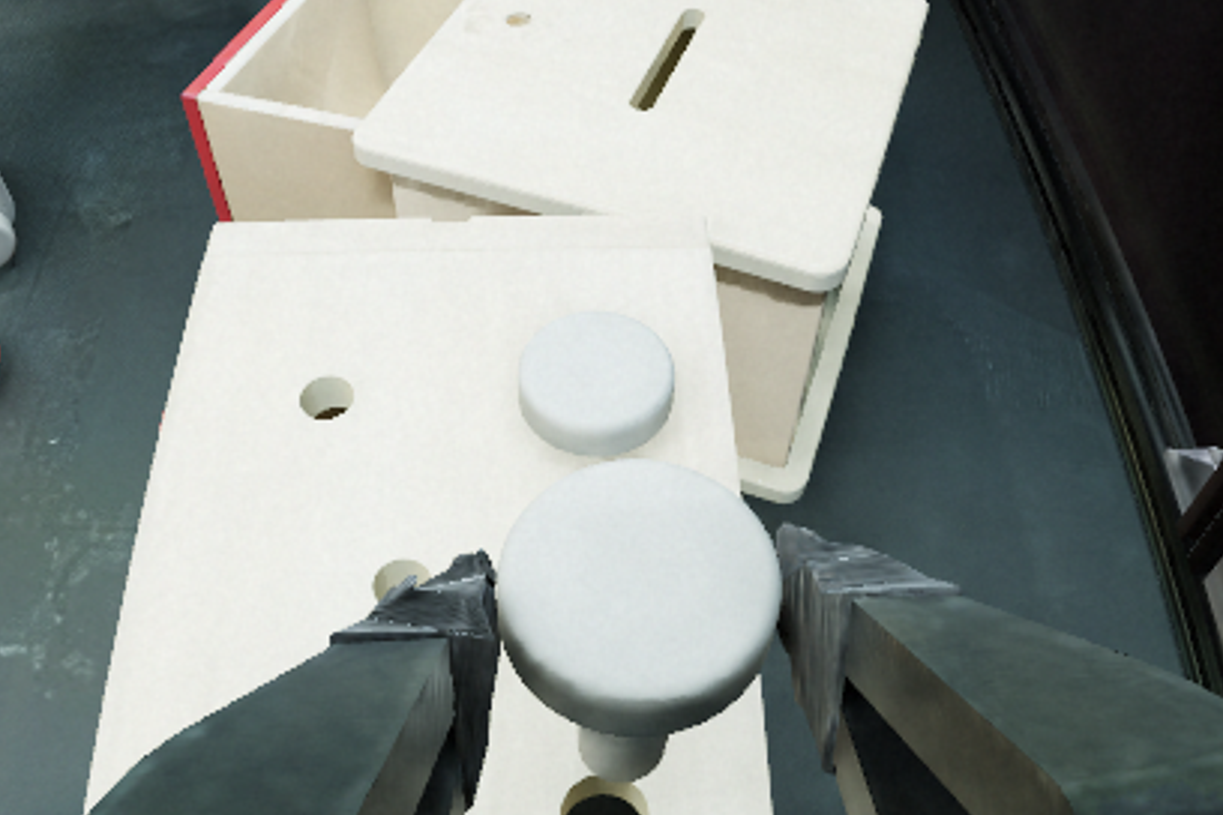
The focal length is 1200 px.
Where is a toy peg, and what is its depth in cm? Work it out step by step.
Pixel: (669, 612)
Opposite edges: (527, 690), (746, 505)
Size in pixels = sqrt((746 - 527)^2 + (690 - 505)^2) = 287 px
Actual size ≈ 3.4 cm
Distance from the camera = focal length * actual size / size in pixels = 1200 * 3.4 / 287 = 14.2 cm
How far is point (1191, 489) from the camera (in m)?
0.354
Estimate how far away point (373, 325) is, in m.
0.275
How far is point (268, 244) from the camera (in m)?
0.292
